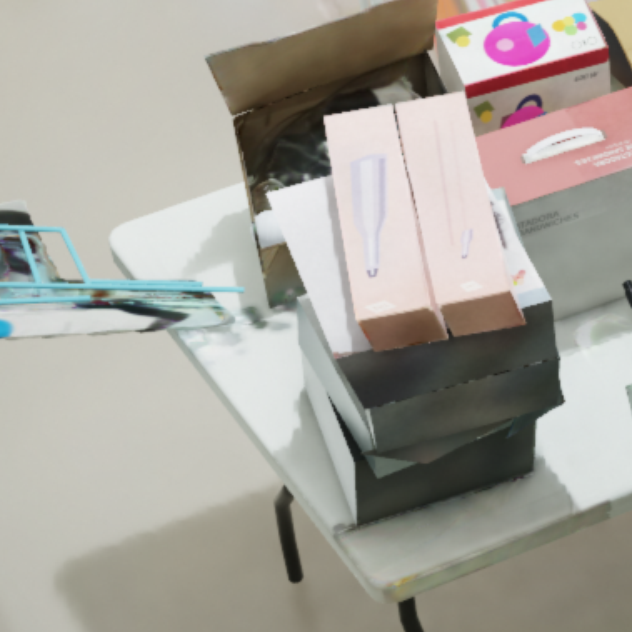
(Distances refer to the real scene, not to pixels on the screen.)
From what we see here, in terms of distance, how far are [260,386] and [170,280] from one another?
202 millimetres

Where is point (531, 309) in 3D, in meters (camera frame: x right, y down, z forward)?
(0.239, -0.007, 2.804)

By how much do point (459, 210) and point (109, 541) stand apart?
4.495ft

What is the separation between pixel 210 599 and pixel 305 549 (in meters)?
0.168

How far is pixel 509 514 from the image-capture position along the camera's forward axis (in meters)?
3.089

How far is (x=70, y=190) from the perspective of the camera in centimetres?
456.8

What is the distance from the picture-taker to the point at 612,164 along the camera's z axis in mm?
3129

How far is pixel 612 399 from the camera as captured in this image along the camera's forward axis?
3189 millimetres

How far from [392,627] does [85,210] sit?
3.566 feet

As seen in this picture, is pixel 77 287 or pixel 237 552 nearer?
pixel 77 287

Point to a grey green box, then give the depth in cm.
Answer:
(414, 437), 290.4 cm

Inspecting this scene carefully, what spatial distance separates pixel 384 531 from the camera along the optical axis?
3.096m

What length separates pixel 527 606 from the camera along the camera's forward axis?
3838 millimetres

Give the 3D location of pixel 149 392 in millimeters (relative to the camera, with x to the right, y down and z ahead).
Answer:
(-277, 127, 4221)

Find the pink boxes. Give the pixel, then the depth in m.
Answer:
[469, 284], 2.759 m

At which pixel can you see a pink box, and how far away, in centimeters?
[376, 264], 279.7 centimeters

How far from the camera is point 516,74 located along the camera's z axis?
329.4cm

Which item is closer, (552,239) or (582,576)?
(552,239)

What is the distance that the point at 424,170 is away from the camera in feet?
9.458

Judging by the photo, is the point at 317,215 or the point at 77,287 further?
the point at 77,287
